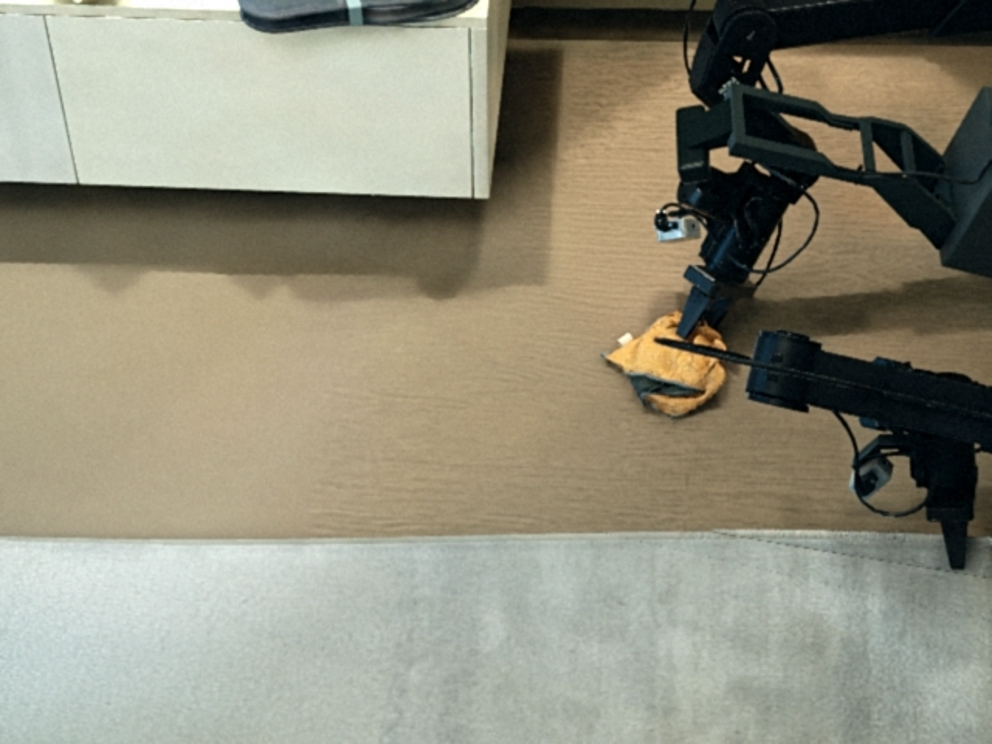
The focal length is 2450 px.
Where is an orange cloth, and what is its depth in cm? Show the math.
Location: (676, 400)
Opposite edges: (641, 336), (701, 404)
Size in the image = √((701 − 641)² + (404 − 336)²) = 91 px
Real size ≈ 11.3 cm
Distance = focal length × real size ÷ size in the image = 2450 × 11.3 ÷ 91 = 304.2 cm
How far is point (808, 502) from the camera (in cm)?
283.1
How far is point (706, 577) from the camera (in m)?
2.656
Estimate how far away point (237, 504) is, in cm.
285.1
